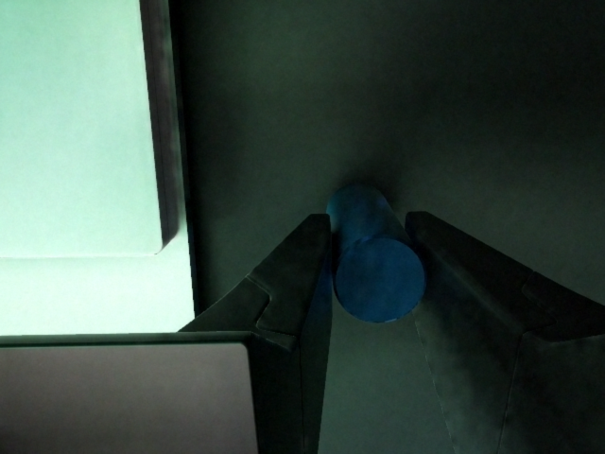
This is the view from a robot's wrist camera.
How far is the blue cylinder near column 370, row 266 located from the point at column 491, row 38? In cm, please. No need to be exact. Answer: About 7 cm, straight-line.
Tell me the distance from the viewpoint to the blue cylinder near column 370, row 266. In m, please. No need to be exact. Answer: Depth: 0.09 m.
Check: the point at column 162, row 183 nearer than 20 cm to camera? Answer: Yes
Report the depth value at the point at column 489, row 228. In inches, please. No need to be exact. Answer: Estimated at 5 in.
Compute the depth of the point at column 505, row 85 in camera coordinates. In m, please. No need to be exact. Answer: I'd estimate 0.13 m.
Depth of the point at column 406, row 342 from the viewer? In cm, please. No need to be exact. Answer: Approximately 15 cm.
